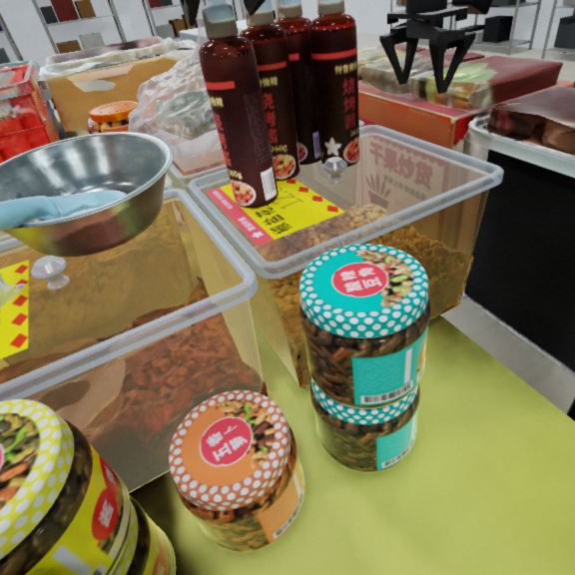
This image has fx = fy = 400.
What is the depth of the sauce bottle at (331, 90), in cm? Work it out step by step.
Actual span ≈ 4.9 cm
Endpoints: (314, 92), (358, 88)
Span in pixels = √((358 - 314)² + (92 - 88)²) = 44 px
Distance = focal length · actual span / span in pixels = 400 · 4.9 / 44 = 44.5 cm
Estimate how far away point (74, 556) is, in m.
0.219
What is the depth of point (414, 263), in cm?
30.6
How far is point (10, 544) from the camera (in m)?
0.188
